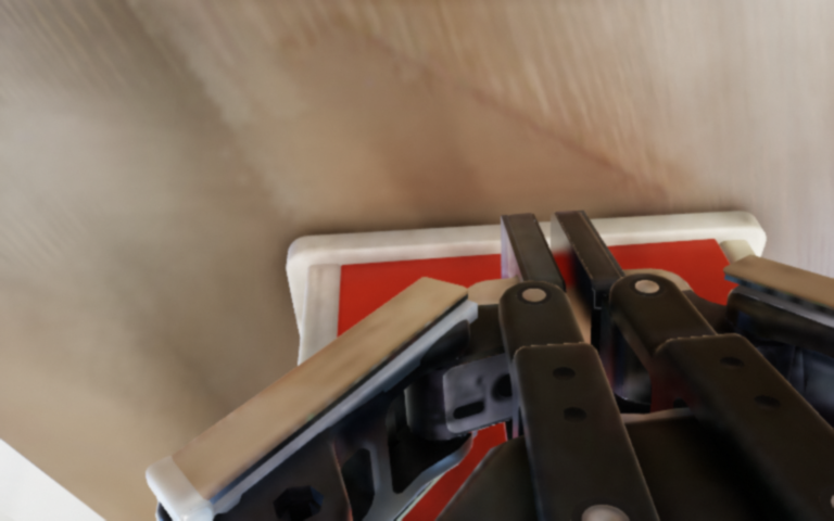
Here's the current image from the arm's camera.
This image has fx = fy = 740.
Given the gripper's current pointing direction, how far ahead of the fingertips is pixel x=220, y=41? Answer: 1.5 in
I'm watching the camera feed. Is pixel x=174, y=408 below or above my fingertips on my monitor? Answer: below
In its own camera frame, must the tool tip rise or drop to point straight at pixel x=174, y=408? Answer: down
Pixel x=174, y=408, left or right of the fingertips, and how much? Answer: left: 4.6 in
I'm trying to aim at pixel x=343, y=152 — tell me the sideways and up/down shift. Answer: left: 1.9 in / up: 0.4 in
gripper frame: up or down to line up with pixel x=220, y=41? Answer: up
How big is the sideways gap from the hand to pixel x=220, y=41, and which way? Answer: left: 3.0 in
